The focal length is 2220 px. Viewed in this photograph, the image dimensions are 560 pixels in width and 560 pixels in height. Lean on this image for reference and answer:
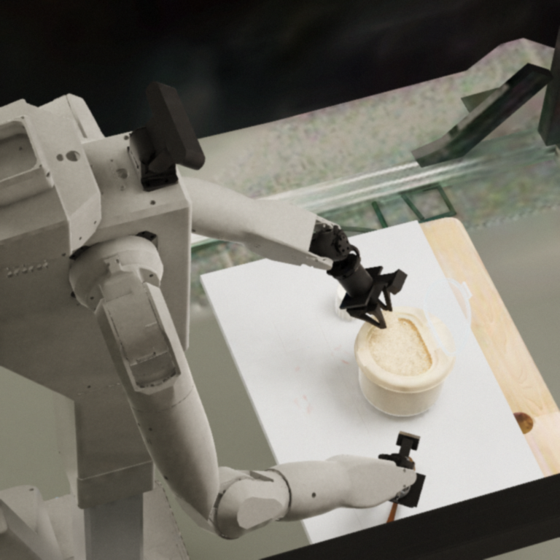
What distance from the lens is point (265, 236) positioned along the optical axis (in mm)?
4280

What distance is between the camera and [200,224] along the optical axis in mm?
4280

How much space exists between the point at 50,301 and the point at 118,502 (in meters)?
0.767

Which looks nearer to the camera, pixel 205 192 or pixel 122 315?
pixel 122 315

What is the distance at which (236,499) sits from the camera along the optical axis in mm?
3832

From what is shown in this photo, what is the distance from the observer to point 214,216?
4272 mm

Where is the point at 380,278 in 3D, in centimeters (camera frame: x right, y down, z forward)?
(19.9, -0.4, 436.6)

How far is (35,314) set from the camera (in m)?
3.742

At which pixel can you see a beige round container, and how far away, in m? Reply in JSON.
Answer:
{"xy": [446, 328], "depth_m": 4.454}

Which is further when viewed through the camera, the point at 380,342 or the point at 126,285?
the point at 380,342

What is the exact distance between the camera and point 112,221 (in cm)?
362.3

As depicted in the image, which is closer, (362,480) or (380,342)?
(362,480)

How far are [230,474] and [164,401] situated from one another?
0.868ft

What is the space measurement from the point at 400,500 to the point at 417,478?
5.4 centimetres

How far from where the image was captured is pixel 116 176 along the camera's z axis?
3669mm

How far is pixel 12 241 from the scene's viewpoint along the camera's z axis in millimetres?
3501

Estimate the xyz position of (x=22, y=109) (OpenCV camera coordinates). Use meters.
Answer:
(-0.422, -0.281, 3.640)

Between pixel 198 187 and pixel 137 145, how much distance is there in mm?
654
